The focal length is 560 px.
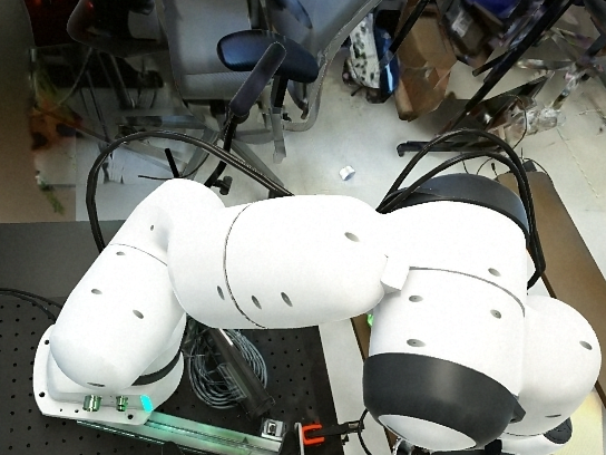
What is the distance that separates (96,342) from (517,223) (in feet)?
1.251

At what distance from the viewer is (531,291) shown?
2.240 meters

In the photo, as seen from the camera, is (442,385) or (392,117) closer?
(442,385)

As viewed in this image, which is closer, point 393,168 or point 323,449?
point 323,449

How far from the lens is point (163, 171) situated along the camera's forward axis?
81.50 inches

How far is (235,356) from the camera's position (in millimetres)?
936

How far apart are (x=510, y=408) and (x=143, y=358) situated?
0.335m

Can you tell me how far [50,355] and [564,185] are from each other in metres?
2.390

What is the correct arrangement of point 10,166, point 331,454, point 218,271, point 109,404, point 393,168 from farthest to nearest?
point 393,168 → point 10,166 → point 331,454 → point 109,404 → point 218,271

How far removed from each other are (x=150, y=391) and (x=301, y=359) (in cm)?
31.6

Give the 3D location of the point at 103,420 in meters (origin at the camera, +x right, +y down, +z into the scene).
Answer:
(-0.297, 0.286, 0.823)

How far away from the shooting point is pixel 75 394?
787mm

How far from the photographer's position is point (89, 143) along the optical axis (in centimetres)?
204.6

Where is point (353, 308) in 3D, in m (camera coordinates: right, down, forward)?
(0.036, 0.058, 0.408)

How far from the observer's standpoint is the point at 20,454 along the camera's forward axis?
82.6cm

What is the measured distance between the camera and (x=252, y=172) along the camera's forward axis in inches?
20.21

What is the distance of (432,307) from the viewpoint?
39.6cm
